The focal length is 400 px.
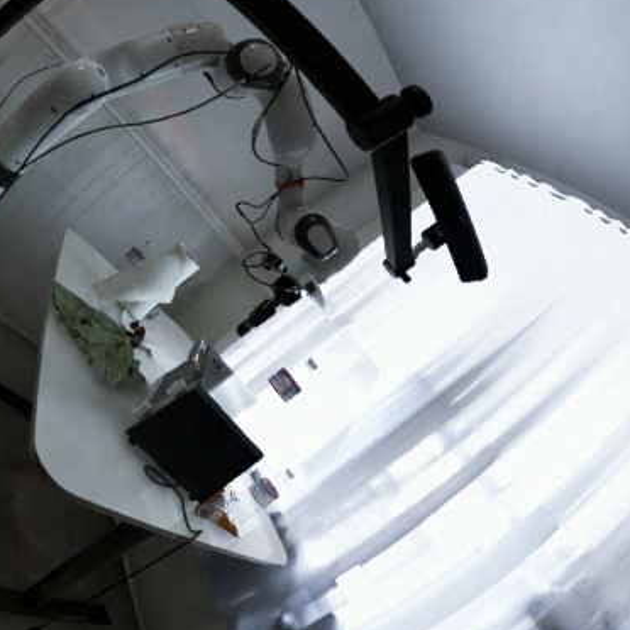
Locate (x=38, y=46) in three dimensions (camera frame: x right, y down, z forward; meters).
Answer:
(-1.134, -1.266, 1.213)

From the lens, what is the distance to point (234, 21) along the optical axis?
157.0cm

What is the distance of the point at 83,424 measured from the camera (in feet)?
2.055

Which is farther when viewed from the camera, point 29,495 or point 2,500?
point 29,495

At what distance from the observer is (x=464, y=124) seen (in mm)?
1905

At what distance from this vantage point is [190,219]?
78.94 inches

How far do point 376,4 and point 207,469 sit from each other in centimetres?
222.0

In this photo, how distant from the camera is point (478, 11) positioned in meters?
1.236

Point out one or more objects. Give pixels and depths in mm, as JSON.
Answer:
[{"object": "water bottle", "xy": [244, 512], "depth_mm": 845}, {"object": "green cloth", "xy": [95, 329], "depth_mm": 820}, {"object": "white paper towel roll", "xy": [171, 271], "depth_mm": 1238}, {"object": "toaster oven", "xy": [176, 414], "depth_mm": 717}]

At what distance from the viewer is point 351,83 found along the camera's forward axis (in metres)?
0.234

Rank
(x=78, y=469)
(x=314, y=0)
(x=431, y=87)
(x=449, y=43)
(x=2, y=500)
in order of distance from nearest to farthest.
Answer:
(x=78, y=469) < (x=2, y=500) < (x=449, y=43) < (x=314, y=0) < (x=431, y=87)

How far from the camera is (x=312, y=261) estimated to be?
92.0 centimetres

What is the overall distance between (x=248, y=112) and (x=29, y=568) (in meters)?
2.149

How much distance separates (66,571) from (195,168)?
1.801 m

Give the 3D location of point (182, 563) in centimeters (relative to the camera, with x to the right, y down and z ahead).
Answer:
(-48.1, 88.8, 120.2)

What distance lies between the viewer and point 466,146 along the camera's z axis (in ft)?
6.619

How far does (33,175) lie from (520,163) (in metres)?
2.290
